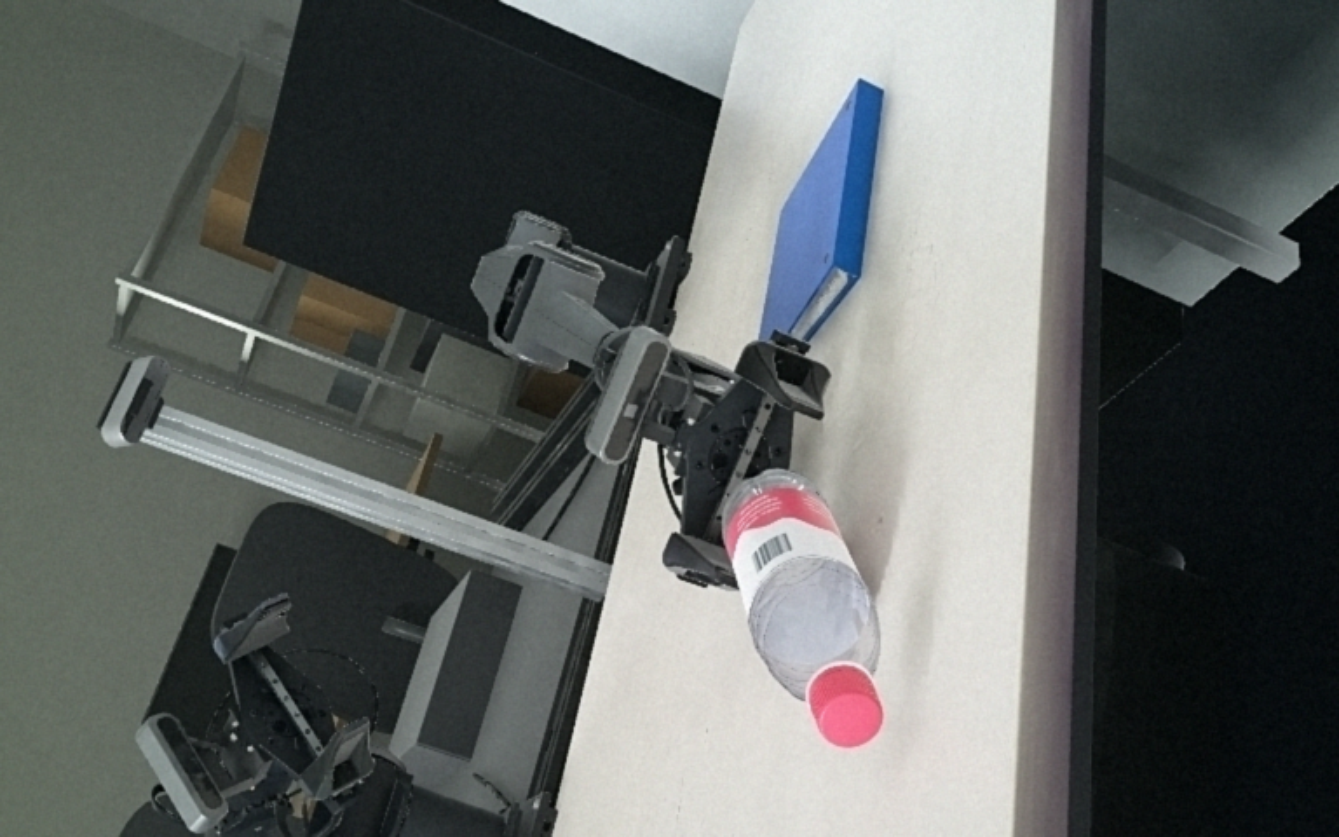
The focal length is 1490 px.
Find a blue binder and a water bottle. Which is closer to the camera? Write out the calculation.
Blue binder: pixel (820, 220), depth ≈ 104.9 cm
Water bottle: pixel (809, 571), depth ≈ 72.5 cm
Depths: 72.5 < 104.9
Answer: water bottle
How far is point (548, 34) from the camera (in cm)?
187.5
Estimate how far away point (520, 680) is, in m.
1.67
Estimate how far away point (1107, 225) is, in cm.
197.6
